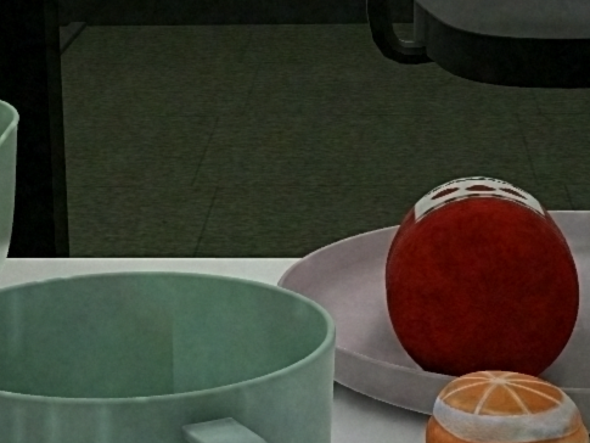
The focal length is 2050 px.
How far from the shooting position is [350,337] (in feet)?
2.90

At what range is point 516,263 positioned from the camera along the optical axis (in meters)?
0.77

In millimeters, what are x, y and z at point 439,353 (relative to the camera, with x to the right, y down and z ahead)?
(55, 50, 778)

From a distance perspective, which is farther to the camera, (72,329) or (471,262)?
(471,262)

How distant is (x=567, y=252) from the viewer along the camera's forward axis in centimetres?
78.8

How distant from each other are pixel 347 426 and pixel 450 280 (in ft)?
0.23

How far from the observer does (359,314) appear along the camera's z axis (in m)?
0.92

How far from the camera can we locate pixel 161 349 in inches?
27.00

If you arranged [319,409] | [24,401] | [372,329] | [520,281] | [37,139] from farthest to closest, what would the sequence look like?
[37,139] > [372,329] > [520,281] > [319,409] > [24,401]

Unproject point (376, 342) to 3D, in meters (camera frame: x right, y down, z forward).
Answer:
(0.035, 0.052, 0.876)

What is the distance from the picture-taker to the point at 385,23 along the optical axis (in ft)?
7.97

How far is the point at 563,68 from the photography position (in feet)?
7.32

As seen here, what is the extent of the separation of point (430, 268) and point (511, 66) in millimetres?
1496

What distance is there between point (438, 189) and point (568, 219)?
0.18m

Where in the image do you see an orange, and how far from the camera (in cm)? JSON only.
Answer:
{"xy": [534, 441], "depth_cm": 69.2}

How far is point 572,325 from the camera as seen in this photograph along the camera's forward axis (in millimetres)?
785

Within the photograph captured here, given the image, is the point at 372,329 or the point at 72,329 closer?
the point at 72,329

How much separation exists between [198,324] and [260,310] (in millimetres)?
25
